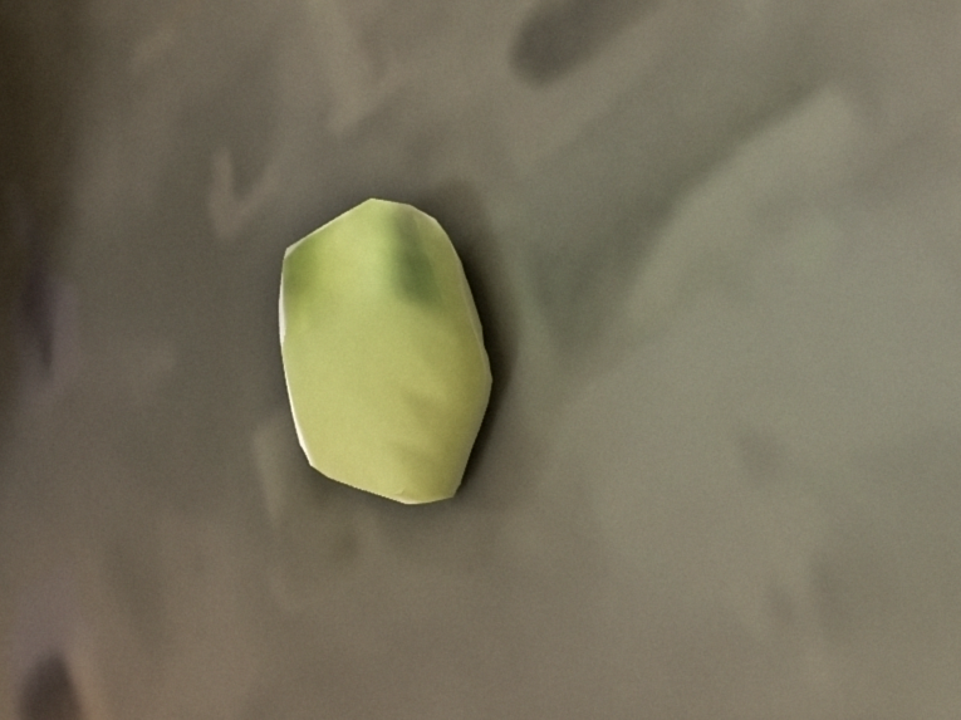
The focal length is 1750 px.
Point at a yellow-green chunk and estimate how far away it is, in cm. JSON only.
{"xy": [397, 273], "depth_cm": 19.1}
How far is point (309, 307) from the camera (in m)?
0.194
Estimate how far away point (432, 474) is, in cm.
19.0
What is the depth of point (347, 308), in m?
0.191
